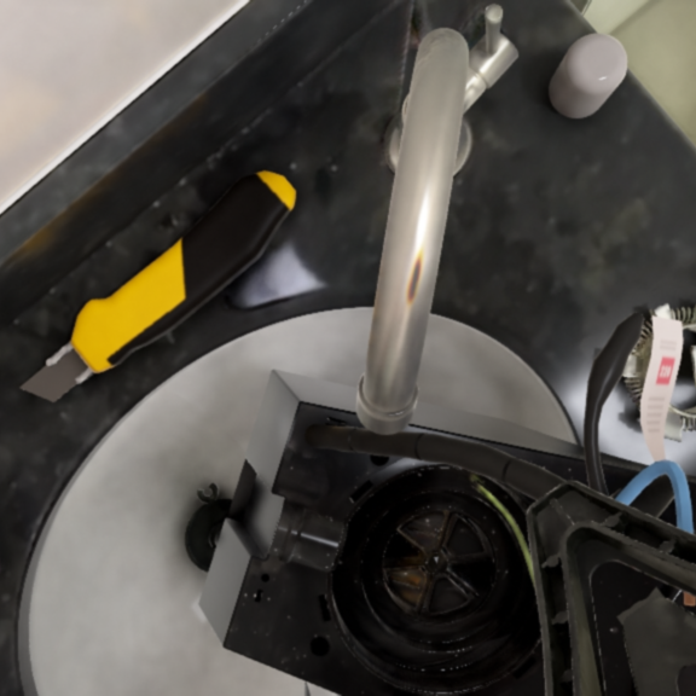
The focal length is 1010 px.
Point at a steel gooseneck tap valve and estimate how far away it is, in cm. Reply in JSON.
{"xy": [483, 64], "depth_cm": 47.2}
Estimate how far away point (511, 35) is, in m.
0.522
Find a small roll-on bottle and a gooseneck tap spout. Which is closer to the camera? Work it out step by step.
Small roll-on bottle: pixel (587, 57), depth: about 46.4 cm
Gooseneck tap spout: pixel (416, 230), depth: about 29.6 cm
Comparison: 29.6 < 46.4
Closer: gooseneck tap spout
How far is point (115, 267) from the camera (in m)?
0.542
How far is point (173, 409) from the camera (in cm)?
61.1
